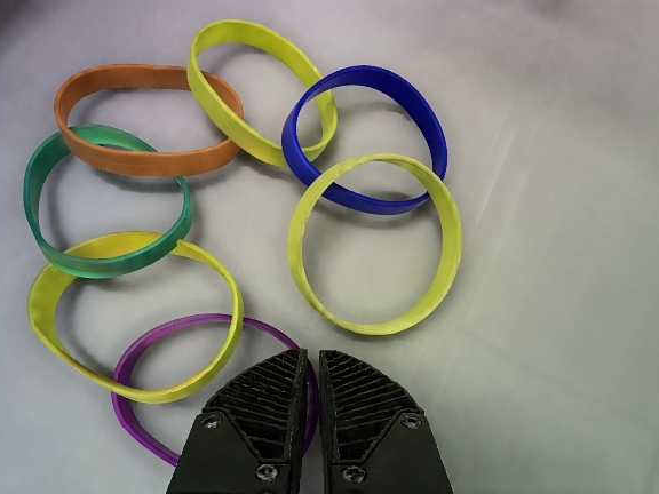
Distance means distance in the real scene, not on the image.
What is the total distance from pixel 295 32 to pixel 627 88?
0.534ft

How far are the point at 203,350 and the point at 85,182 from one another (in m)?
0.090

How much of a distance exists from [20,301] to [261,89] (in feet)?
0.447

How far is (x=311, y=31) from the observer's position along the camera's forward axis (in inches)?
8.60

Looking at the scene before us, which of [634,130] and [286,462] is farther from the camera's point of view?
[634,130]

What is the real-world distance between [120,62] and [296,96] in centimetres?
8.5

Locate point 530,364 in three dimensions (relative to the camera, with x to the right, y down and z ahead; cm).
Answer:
(7.9, 4.6, 17.8)

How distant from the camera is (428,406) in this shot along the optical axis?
17.1cm

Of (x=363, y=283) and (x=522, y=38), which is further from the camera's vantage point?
(x=522, y=38)

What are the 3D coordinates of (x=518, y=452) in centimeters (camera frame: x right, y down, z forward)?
(7.1, 7.7, 16.8)

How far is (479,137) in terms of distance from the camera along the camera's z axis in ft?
0.676

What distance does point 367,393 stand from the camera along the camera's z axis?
127 mm

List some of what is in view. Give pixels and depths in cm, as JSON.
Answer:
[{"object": "blue wristband", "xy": [435, 144], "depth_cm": 19.7}, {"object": "green wristband", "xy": [36, 165], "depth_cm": 17.4}, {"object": "purple wristband", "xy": [176, 324], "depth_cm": 16.2}, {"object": "orange wristband", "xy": [89, 78], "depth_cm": 18.9}, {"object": "yellow wristband", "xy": [39, 300], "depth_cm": 15.5}]

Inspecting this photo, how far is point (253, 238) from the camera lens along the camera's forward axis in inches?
7.34

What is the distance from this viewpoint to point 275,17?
220 millimetres

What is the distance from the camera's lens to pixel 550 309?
7.27 inches

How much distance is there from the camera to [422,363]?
0.176 metres

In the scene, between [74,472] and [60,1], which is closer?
[74,472]
